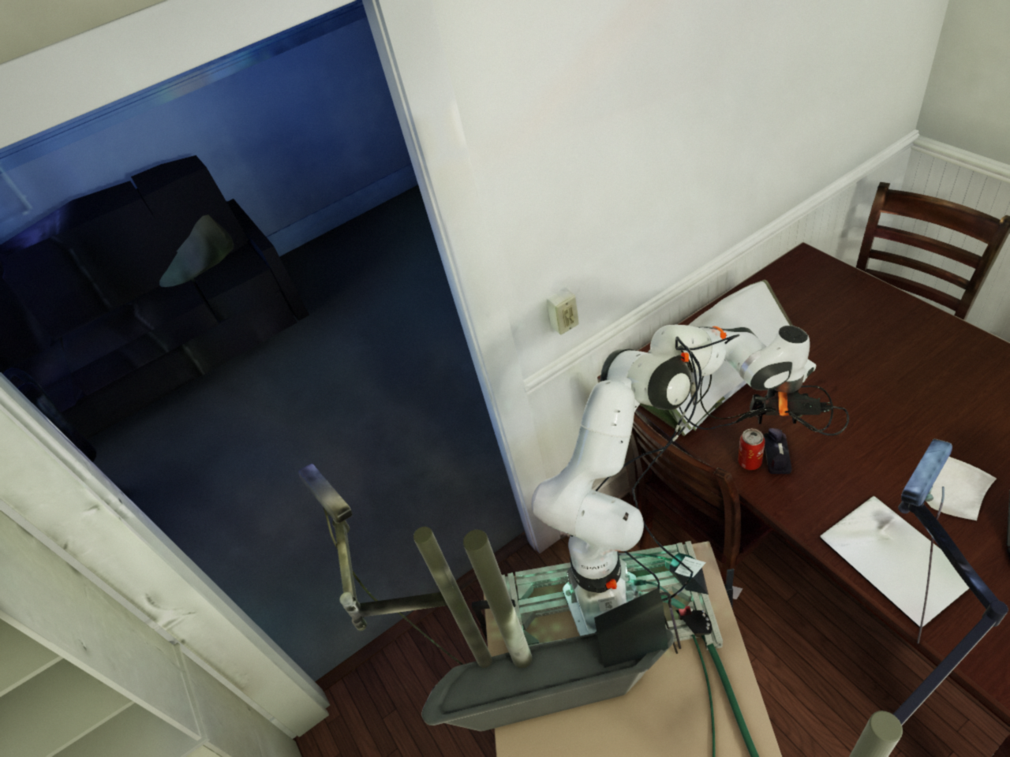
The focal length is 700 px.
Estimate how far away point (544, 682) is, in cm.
152.5
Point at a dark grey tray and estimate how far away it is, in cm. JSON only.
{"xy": [491, 691], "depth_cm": 153.3}
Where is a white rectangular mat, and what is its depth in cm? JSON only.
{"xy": [895, 576], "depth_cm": 172.3}
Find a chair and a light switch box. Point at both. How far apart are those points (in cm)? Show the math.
Chair: at (934, 214), depth ≈ 240.7 cm
Light switch box: at (559, 307), depth ≈ 200.6 cm
Difference in the image plane ≈ 136.1 cm
Depth difference = 240.7 − 200.6 = 40.1 cm
Distance = √(difference in the image plane² + depth difference²) = √(136.1² + 40.1²) = 141.9 cm
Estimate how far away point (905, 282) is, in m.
2.583
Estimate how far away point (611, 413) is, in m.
1.468
